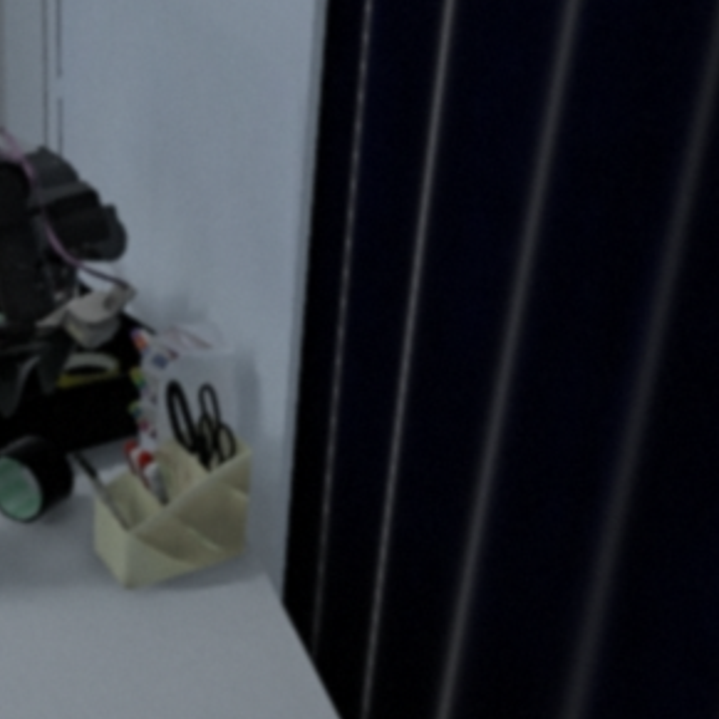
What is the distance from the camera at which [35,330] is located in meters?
1.16

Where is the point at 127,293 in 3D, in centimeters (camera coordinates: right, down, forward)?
(-24.3, -7.1, 115.1)

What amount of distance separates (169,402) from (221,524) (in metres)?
0.15

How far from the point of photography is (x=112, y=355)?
1.60m

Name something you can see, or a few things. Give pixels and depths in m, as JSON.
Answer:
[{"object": "cream desk organiser", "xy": [179, 534], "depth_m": 1.190}, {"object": "black tape roll", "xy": [18, 492], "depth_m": 1.315}]

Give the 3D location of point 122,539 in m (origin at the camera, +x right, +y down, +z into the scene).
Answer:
(-0.245, 0.184, 1.165)

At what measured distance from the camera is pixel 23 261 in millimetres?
1162

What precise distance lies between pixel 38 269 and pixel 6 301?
0.05m

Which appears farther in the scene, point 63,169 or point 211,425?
point 63,169

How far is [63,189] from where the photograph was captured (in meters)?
1.19

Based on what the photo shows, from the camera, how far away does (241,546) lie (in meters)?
1.25

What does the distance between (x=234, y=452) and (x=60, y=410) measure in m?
0.28

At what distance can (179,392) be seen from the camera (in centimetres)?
122.3

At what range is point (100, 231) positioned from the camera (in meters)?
1.20

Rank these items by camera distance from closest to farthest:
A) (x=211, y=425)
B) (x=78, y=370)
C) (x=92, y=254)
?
(x=211, y=425), (x=92, y=254), (x=78, y=370)

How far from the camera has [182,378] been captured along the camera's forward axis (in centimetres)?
125.6

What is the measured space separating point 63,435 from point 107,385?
0.08m
